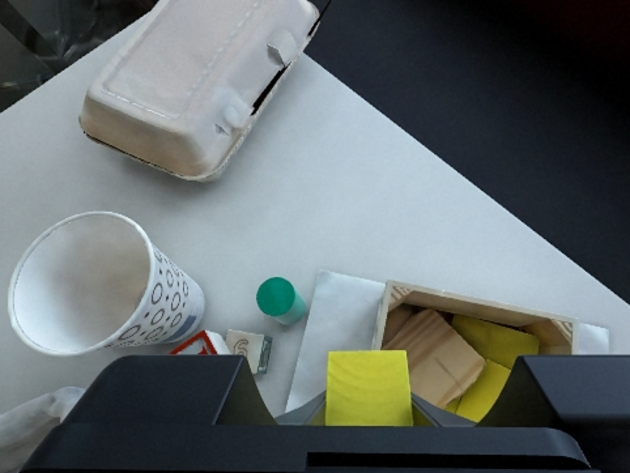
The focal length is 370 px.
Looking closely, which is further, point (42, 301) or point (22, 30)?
point (22, 30)

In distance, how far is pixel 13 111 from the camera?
0.436 m

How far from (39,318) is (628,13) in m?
0.856

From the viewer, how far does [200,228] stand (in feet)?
1.191

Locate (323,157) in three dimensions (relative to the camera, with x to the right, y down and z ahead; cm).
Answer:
(1.0, -8.0, 37.5)

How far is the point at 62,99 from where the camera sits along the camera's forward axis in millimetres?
435

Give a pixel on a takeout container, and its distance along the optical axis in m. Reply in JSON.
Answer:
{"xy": [226, 21], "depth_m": 0.347}

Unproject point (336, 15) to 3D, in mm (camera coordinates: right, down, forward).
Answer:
(48, -469, 784)

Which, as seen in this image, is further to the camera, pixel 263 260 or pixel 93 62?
pixel 93 62

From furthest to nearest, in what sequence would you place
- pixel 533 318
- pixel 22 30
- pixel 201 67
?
pixel 22 30
pixel 201 67
pixel 533 318

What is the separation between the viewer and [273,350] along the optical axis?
12.48 inches

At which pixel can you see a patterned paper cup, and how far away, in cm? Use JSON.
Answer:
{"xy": [88, 312], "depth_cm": 28.6}

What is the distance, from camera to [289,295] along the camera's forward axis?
269mm

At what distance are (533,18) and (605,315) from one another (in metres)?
0.645

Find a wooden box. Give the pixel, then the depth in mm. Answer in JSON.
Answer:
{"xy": [396, 315], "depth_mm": 307}

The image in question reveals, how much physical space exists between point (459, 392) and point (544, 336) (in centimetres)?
7.6

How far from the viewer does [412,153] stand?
365mm

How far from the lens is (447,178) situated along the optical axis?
35.2cm

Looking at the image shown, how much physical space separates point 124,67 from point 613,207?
0.709 m

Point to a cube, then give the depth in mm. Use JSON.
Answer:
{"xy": [234, 339], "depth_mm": 294}

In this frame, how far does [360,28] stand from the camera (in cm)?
76.6
